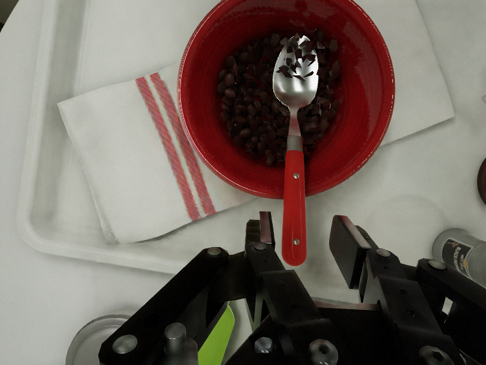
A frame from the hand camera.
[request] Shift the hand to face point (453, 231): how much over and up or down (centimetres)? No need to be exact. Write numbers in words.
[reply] Right sixteen centimetres, then down five centimetres.
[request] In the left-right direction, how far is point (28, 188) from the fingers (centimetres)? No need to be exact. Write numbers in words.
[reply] Left twenty-three centimetres.
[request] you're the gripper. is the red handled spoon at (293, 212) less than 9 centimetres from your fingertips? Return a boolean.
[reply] True
